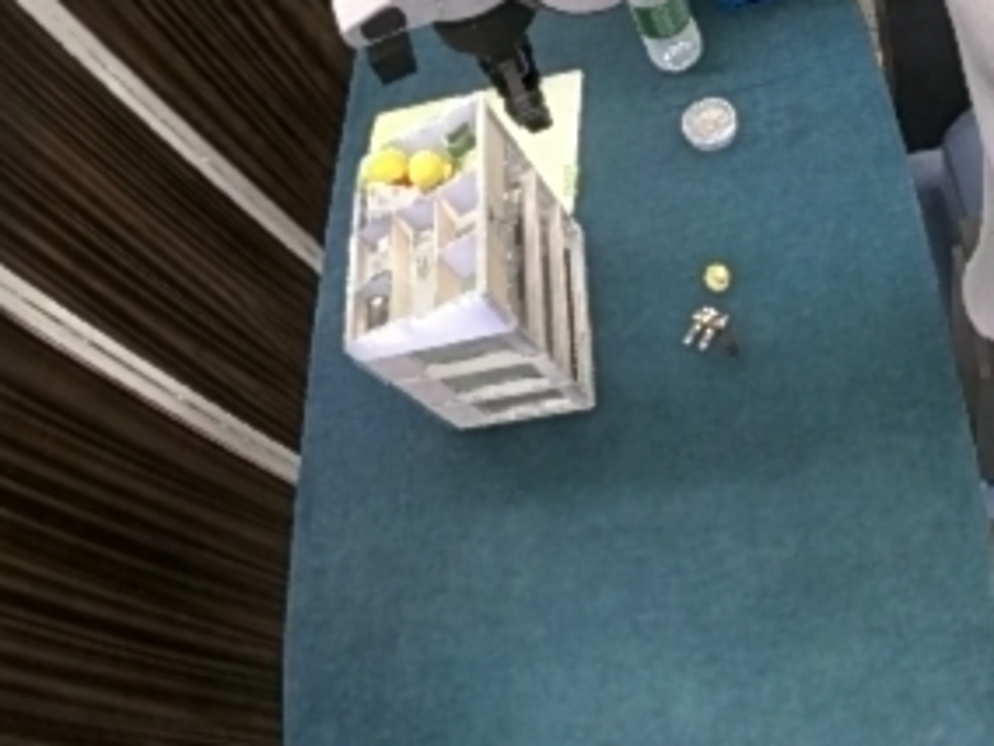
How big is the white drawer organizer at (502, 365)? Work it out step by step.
True span ~ 31.4 cm
Edges: (449, 109), (473, 427)
Span in the image = sqrt((473 - 449)**2 + (427 - 109)**2) = 319 px
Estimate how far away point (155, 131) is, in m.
1.38
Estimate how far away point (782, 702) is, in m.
0.72
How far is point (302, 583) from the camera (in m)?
0.91
